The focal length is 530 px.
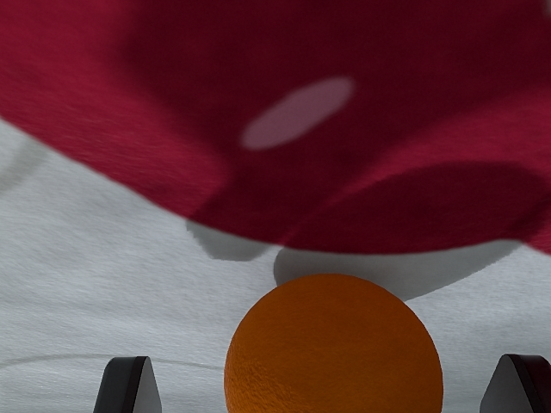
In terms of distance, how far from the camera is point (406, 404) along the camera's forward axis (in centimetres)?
8.3

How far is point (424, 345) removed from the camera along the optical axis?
9.1 cm

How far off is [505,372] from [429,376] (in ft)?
0.053

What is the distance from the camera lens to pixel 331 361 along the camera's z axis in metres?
0.083

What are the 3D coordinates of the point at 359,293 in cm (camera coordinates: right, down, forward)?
(1.5, 1.5, 9.3)

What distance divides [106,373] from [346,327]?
4.2cm

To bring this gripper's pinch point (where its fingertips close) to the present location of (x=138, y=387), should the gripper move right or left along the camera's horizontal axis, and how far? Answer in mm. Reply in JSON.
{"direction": "left", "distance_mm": 32}

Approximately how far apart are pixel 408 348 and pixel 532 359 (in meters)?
0.023

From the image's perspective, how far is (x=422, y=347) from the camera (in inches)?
3.55

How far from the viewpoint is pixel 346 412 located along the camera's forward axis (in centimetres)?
8.1

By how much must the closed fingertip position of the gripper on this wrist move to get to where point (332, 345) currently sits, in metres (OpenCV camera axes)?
(0.000, -0.008, -0.022)

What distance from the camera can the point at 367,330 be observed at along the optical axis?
0.086 meters

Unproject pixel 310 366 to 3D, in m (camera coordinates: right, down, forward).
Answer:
(0.005, 0.025, 0.083)

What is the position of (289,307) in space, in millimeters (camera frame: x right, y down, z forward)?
(2, 17, 92)

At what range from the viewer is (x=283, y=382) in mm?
84

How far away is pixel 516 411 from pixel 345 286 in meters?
0.035

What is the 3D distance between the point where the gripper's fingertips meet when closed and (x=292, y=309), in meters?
0.020

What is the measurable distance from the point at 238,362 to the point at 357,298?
2.3 cm

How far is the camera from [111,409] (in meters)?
0.085

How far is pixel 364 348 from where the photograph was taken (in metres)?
0.084
